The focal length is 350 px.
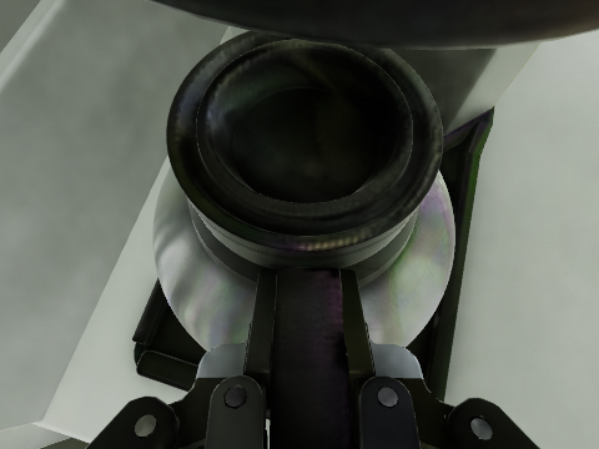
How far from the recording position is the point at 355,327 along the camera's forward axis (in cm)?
9.8

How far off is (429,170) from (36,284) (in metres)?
0.23

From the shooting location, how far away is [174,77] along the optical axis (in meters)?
0.30

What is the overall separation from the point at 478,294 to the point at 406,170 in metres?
0.21

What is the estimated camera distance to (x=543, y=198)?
0.30 metres

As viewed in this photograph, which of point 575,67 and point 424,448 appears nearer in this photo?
point 424,448

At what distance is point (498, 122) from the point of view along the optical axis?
0.33 m

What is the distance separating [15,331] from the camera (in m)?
0.21

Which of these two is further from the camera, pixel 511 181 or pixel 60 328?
pixel 511 181

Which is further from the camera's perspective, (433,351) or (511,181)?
(511,181)

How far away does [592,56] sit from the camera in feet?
1.18

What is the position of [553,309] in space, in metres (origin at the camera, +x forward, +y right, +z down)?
(0.271, 0.195, 0.066)

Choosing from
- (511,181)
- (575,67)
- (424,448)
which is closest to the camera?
(424,448)

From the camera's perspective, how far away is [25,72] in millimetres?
173

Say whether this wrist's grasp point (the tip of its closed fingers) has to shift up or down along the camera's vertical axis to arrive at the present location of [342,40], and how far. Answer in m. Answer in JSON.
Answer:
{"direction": "up", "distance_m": 0.040}

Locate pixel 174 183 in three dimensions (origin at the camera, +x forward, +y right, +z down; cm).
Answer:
(16.5, -5.8, -1.9)

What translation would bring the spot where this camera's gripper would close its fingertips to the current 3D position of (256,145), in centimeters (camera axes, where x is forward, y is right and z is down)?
(0.4, -1.8, -5.1)

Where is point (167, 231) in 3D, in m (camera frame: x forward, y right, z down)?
(0.159, -0.059, 0.003)

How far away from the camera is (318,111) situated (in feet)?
0.44

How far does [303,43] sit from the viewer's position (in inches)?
4.91

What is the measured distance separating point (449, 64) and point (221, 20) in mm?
219

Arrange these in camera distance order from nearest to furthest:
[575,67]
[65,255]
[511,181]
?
[65,255] → [511,181] → [575,67]

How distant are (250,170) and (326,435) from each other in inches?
3.27

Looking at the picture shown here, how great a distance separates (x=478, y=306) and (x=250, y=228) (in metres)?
0.24

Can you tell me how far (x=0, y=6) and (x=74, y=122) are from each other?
61 millimetres

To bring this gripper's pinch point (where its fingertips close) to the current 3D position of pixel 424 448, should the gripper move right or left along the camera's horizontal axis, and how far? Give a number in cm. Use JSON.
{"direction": "right", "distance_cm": 2.5}

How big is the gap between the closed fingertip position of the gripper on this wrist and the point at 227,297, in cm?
3.8
